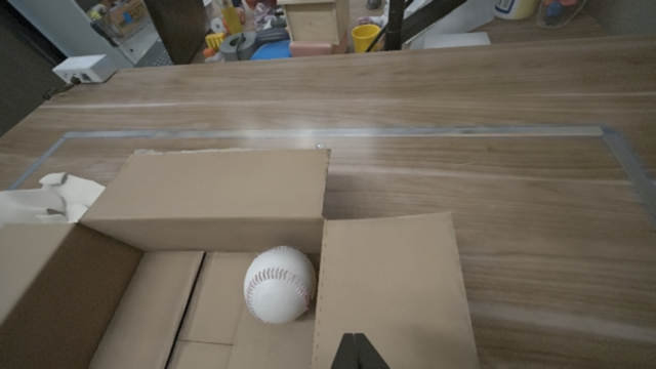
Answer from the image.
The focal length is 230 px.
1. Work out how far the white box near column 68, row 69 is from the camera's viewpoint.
Around 64.4 centimeters.
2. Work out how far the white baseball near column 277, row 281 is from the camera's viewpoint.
Around 20.9 centimeters.
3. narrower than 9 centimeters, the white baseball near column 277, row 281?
Yep.
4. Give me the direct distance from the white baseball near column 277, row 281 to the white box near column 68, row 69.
Around 89.8 centimeters.
